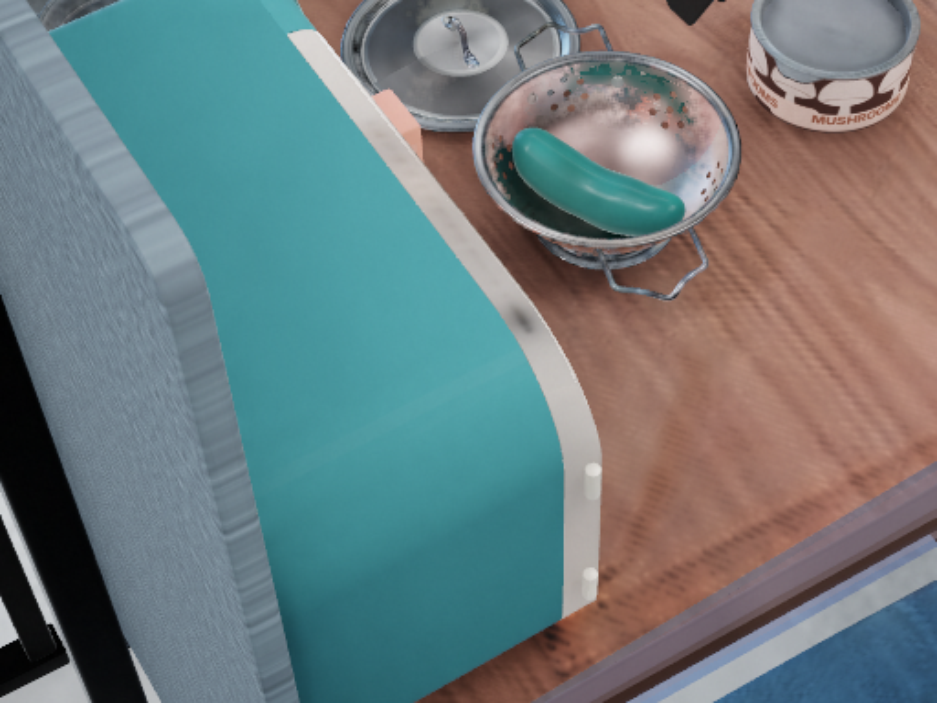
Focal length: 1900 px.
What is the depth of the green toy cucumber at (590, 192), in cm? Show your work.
Actual size ~ 2.0 cm
Edges: (579, 217), (603, 168)
Apparent size = sqrt((603 - 579)**2 + (217 - 168)**2) = 55 px
Depth = focal length * actual size / apparent size = 1900 * 2.0 / 55 = 69.1 cm
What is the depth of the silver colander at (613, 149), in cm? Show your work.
Actual size ~ 8.6 cm
Edges: (558, 256), (661, 60)
Apparent size = sqrt((661 - 558)**2 + (256 - 60)**2) = 221 px
Depth = focal length * actual size / apparent size = 1900 * 8.6 / 221 = 73.9 cm
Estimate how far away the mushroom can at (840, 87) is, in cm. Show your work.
Actual size ~ 6.3 cm
Edges: (746, 72), (903, 97)
Apparent size = sqrt((903 - 746)**2 + (97 - 72)**2) = 159 px
Depth = focal length * actual size / apparent size = 1900 * 6.3 / 159 = 75.3 cm
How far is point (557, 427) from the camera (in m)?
0.525
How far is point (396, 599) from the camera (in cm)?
53.3
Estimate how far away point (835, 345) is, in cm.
70.0
